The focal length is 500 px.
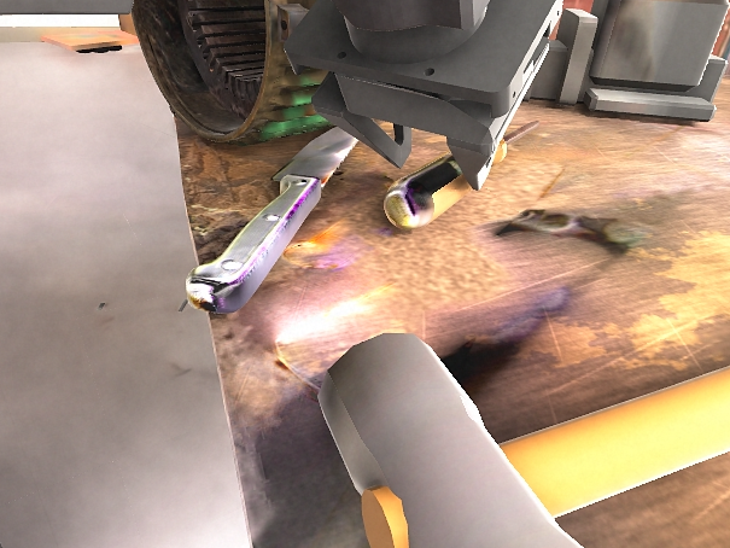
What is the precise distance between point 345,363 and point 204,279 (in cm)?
8.5

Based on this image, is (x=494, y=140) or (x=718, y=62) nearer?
(x=494, y=140)

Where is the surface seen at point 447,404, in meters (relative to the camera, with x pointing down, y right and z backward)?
(0.030, 0.019, -0.116)

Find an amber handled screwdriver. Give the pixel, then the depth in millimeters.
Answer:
[426, 194], 248 millimeters

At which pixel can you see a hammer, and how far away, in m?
(391, 449), 0.110 m

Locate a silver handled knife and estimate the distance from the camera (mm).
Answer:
(309, 172), 306 mm

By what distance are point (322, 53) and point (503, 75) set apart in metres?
0.077

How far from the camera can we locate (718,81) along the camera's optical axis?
18.90 inches

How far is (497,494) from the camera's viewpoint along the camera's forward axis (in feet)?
0.321

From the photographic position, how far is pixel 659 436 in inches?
4.92

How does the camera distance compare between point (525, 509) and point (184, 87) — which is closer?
point (525, 509)

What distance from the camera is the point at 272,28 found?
26.7 centimetres

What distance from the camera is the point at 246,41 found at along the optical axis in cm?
39.3

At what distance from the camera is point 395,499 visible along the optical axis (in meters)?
0.103

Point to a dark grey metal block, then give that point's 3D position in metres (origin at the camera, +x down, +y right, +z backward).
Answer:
(649, 48), at (-0.207, 0.261, -0.466)

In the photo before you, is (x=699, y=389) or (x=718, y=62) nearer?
(x=699, y=389)

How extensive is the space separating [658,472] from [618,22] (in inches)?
18.16

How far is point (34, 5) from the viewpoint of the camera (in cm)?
22.5

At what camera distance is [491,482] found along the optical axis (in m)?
0.100

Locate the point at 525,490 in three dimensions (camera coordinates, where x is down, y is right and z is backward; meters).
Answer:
(0.044, 0.032, -0.103)

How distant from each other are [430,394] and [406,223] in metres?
0.147
